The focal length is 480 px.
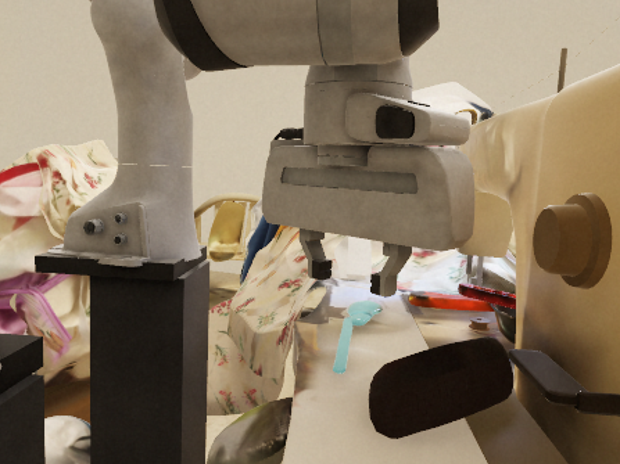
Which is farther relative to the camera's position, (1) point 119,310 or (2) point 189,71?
(2) point 189,71

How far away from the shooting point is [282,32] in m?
0.28

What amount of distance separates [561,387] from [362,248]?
0.56 metres

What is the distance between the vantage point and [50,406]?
47.12 inches

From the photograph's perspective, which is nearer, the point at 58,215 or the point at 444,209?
the point at 444,209

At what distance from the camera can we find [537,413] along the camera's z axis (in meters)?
0.32

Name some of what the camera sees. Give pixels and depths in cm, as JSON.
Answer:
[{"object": "red thread snips", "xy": [495, 298], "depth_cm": 48.4}, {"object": "sewing machine lever", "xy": [616, 405], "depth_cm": 21.5}]

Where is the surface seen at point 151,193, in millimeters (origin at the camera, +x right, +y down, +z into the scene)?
(-227, -56, 687)

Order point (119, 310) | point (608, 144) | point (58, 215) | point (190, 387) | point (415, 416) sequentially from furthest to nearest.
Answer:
point (58, 215)
point (190, 387)
point (119, 310)
point (415, 416)
point (608, 144)

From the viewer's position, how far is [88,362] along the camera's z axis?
1244 millimetres

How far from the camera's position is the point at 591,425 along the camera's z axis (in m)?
0.25

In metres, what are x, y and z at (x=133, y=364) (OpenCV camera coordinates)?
(-0.258, 0.195, 0.705)

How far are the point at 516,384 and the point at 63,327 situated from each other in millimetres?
1112

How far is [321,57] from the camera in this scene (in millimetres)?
303

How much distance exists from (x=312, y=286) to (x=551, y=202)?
42.2cm

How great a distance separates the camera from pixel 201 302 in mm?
785

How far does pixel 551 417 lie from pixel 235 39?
11.86 inches

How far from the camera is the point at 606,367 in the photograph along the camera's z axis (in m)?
0.24
